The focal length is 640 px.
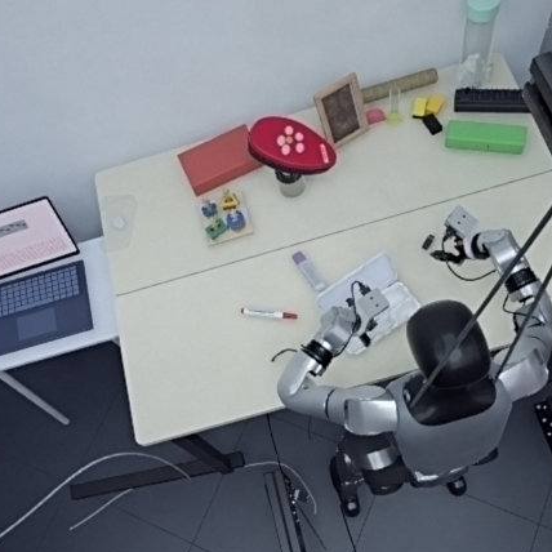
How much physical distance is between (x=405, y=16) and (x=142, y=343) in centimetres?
101.0

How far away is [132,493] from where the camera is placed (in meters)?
2.175

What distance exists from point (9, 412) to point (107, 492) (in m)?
0.527

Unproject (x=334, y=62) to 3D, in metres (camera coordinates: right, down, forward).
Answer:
(0.147, -0.531, 1.681)

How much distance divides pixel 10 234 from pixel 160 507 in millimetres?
1033

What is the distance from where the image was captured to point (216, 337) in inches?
60.88

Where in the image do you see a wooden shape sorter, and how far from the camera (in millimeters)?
(225,239), 1646 millimeters

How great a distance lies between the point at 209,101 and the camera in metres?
1.691

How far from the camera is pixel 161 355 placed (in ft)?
5.073

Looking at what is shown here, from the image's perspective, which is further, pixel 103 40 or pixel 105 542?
pixel 105 542

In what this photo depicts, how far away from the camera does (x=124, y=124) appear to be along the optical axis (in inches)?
66.45

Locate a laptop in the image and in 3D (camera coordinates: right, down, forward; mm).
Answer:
(7,328), at (-751, 149, 1786)

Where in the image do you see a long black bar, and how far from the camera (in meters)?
(464, 103), 1.688 meters

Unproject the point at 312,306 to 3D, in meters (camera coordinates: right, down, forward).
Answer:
(0.088, 0.076, 1.545)

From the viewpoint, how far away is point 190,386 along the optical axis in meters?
1.502

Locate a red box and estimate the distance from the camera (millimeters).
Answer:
[218,157], 1706 millimeters

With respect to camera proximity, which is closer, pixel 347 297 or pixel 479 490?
pixel 347 297

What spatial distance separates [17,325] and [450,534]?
146.0 cm

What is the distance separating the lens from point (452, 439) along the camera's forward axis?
111.8 centimetres

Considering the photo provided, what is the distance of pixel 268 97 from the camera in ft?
5.679

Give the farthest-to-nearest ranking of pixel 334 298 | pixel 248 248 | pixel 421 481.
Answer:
pixel 248 248 > pixel 334 298 > pixel 421 481
